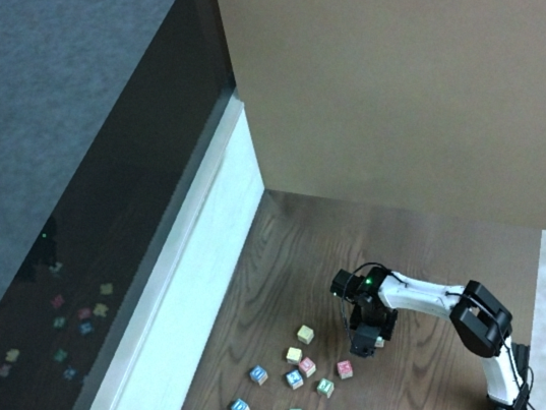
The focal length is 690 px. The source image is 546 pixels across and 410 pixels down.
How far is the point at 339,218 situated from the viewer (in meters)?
2.02

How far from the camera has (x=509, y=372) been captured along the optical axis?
140.9cm

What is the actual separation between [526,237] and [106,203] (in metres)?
1.19

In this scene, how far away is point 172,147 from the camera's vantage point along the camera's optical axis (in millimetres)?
1513

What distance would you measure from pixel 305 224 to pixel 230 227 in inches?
10.26

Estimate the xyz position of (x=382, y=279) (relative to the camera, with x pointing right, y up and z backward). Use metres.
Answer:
(0.233, -0.157, -1.465)

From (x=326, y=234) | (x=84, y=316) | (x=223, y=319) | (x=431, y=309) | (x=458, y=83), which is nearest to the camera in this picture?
(x=84, y=316)

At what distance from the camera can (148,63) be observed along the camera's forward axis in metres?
1.35

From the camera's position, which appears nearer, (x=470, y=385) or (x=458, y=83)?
(x=458, y=83)

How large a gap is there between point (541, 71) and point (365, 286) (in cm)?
58.4

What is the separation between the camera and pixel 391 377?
1.71 meters

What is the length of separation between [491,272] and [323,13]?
83.9 cm

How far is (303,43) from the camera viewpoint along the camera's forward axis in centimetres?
158.1

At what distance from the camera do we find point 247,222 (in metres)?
2.01

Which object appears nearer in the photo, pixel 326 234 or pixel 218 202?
pixel 218 202

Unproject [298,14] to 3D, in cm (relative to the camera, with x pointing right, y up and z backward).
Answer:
(5.5, 41.5, -152.0)

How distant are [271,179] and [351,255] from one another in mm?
337

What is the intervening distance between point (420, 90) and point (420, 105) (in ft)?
0.16

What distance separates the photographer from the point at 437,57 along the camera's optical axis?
150.8 cm

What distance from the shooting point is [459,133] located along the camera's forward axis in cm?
168.0

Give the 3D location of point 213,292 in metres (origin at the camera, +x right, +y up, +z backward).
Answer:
(-0.158, -0.230, -1.818)

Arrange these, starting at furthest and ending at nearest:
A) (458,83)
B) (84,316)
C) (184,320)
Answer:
(184,320) → (458,83) → (84,316)

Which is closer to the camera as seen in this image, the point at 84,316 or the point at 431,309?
the point at 84,316
